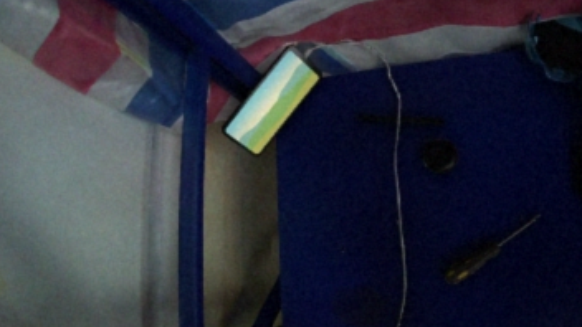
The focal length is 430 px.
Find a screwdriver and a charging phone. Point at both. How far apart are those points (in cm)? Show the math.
Screwdriver: pixel (478, 256), depth ≈ 48.8 cm
Charging phone: pixel (293, 81), depth ≈ 60.4 cm
Gap across the image ≈ 32.6 cm
Depth gap = 60.4 − 48.8 = 11.6 cm
Total distance = √(gap across the image² + depth gap²) = √(32.6² + 11.6²) = 34.6 cm
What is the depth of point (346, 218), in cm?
57.0
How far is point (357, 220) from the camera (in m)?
0.564
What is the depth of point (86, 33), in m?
0.333
